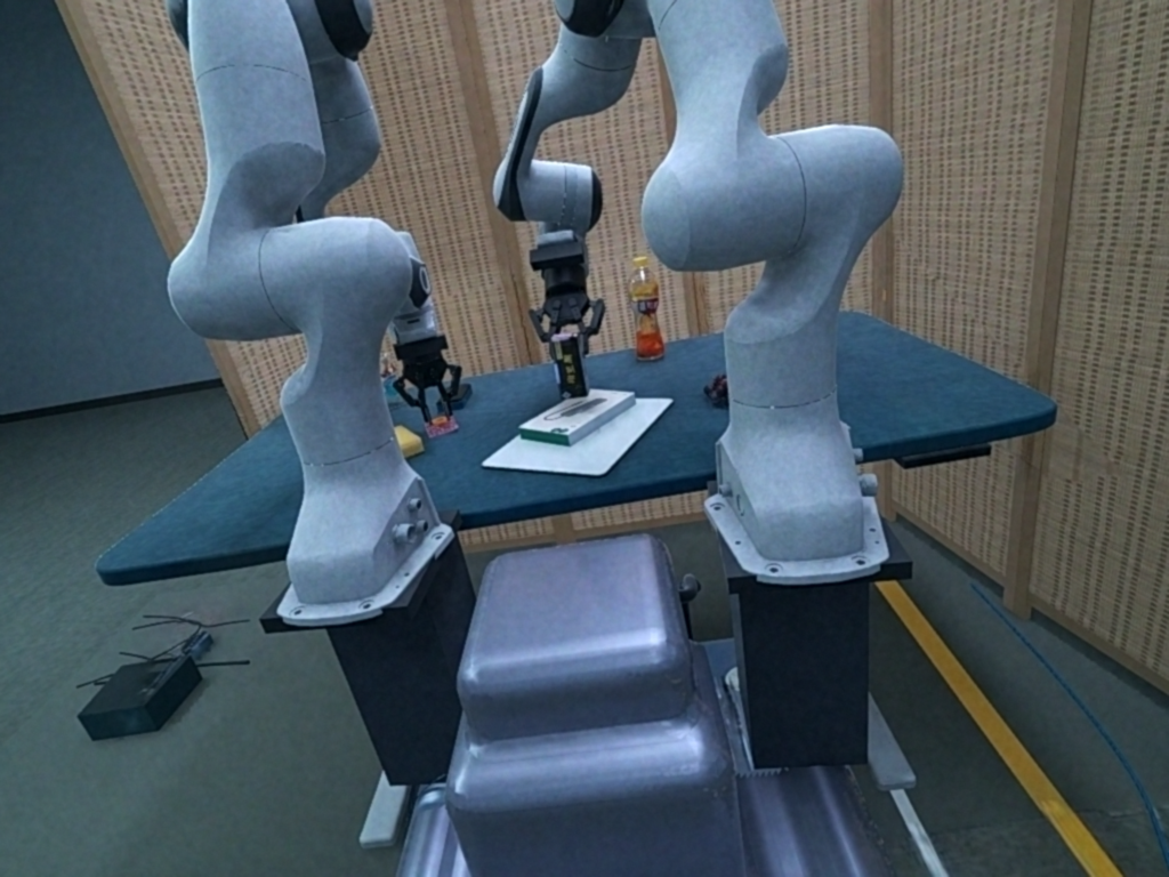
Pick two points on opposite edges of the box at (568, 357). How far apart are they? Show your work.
True size ≈ 11.0 cm
Edge pixels: (564, 334), (575, 398)
Apparent size = √((575 - 564)² + (398 - 334)²) = 65 px
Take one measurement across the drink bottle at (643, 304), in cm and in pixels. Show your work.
True size ≈ 19.8 cm
Edge pixels: (640, 267), (649, 359)
Apparent size = √((649 - 640)² + (359 - 267)²) = 92 px
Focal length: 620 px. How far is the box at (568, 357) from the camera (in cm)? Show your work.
Depth = focal length · true size / apparent size = 620 · 11.0 / 65 = 104.9 cm
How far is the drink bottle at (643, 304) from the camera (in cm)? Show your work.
Depth = focal length · true size / apparent size = 620 · 19.8 / 92 = 133.4 cm
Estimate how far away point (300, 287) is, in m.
0.615
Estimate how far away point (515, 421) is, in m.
1.168
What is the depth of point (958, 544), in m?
1.658
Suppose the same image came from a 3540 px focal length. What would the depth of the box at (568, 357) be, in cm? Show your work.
Depth = focal length · true size / apparent size = 3540 · 11.0 / 65 = 599.1 cm
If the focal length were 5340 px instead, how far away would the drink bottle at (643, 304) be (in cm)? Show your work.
Depth = focal length · true size / apparent size = 5340 · 19.8 / 92 = 1149.3 cm
